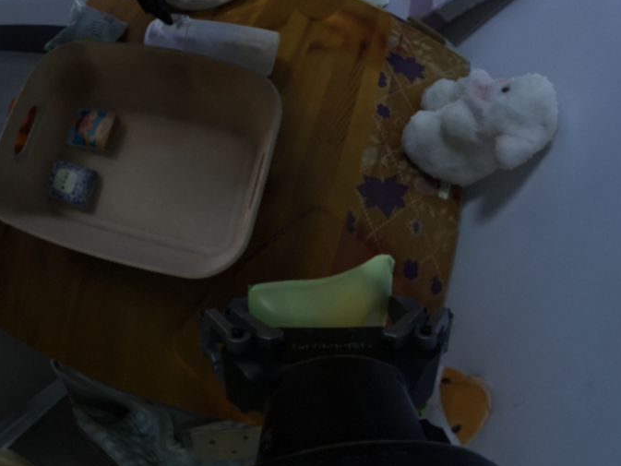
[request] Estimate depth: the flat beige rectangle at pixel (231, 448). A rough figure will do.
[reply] 38cm
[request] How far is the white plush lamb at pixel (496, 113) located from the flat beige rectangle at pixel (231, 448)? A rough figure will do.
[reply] 61cm
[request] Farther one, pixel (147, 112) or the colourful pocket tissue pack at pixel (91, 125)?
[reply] pixel (147, 112)
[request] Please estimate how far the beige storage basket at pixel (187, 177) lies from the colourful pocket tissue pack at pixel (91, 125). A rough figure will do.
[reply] 15cm
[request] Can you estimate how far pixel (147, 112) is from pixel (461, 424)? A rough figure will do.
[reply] 55cm
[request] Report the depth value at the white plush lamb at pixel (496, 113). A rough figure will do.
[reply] 30cm
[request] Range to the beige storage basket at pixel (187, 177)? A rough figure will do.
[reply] 35cm
